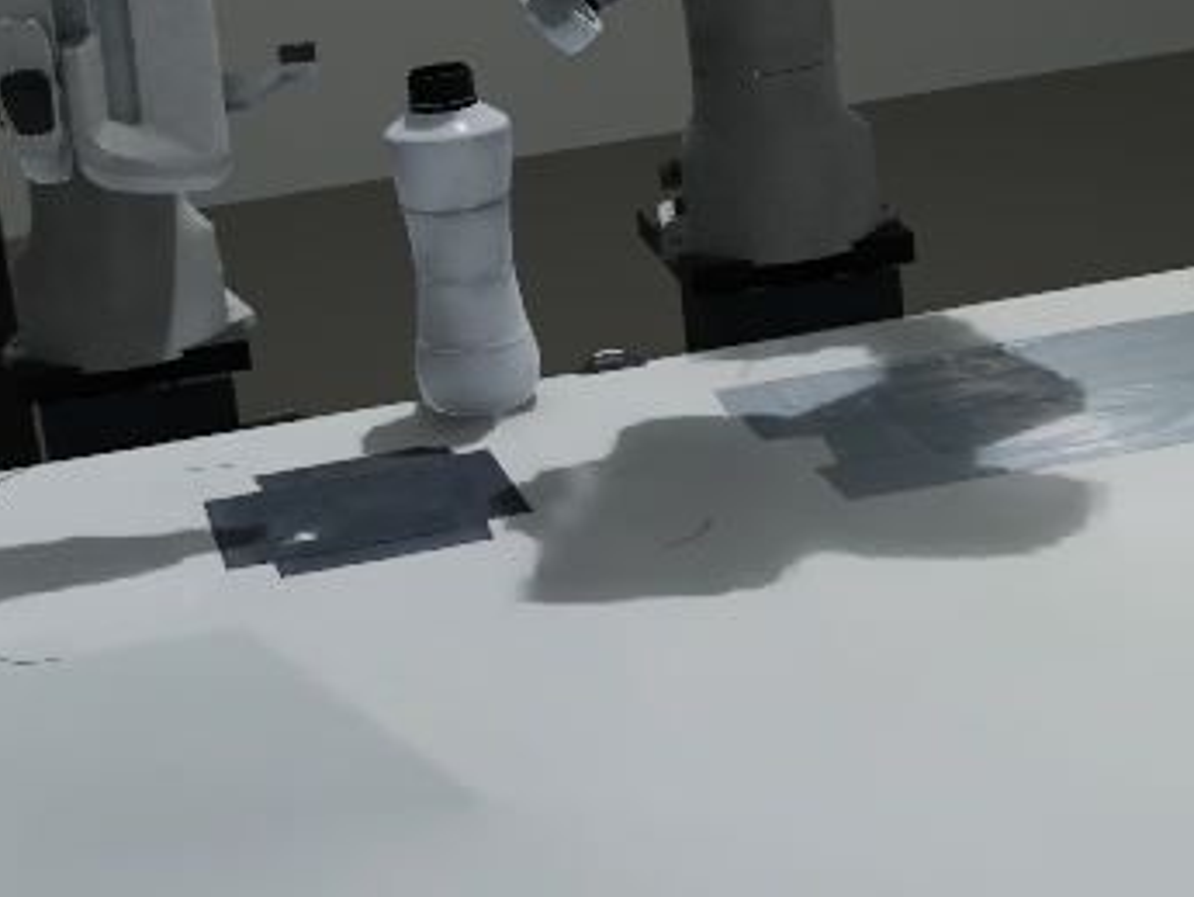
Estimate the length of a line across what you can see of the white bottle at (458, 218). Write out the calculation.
Physical size: about 18.4 cm
Opposite edges: (437, 62), (484, 412)
Apparent size = sqrt((484 - 437)^2 + (412 - 62)^2) = 353 px
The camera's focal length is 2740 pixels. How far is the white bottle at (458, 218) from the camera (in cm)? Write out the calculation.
Depth = focal length * physical size / apparent size = 2740 * 18.4 / 353 = 142.8 cm
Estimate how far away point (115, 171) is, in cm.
128.5
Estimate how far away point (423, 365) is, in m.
1.44
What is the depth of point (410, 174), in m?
1.41
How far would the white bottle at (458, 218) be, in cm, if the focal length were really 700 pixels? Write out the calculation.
Depth = focal length * physical size / apparent size = 700 * 18.4 / 353 = 36.5 cm
